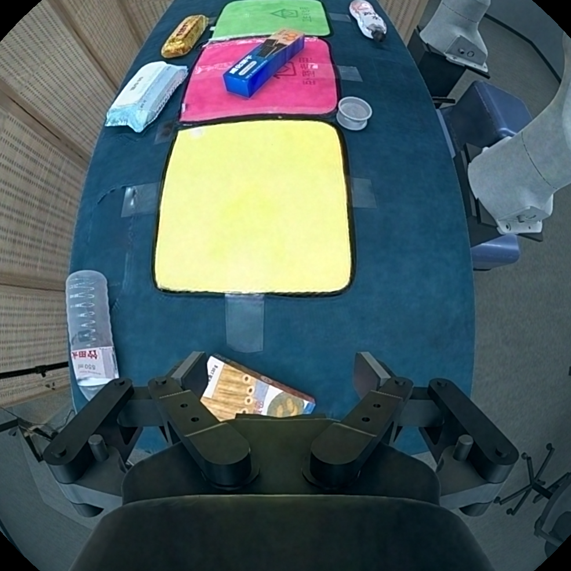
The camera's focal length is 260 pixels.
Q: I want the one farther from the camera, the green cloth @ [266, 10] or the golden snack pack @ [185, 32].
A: The green cloth.
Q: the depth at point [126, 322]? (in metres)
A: ~0.347 m.
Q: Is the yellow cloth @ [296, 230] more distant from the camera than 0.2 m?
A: Yes.
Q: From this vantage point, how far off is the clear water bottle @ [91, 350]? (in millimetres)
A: ~283 mm.
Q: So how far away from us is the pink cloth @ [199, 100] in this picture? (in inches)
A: ~15.1 in.
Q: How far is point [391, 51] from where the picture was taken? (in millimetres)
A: ~404 mm.
